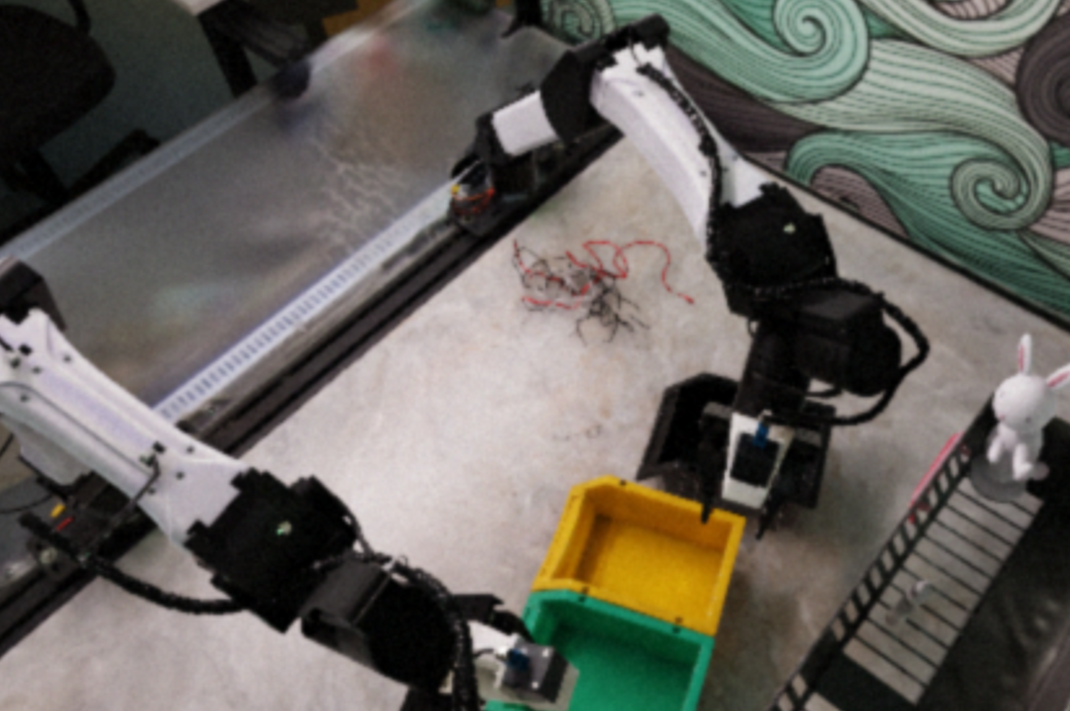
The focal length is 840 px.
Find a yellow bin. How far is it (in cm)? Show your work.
Position in the image: (629, 561)
Edge pixels: (556, 529), (729, 575)
Size in pixels = sqrt((729 - 556)^2 + (575 - 529)^2) = 179 px
Real size ≈ 18.1 cm
Depth = focal length * real size / size in pixels = 840 * 18.1 / 179 = 84.9 cm
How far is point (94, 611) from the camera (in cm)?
85.6
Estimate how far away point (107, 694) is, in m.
0.811
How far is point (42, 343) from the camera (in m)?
0.516
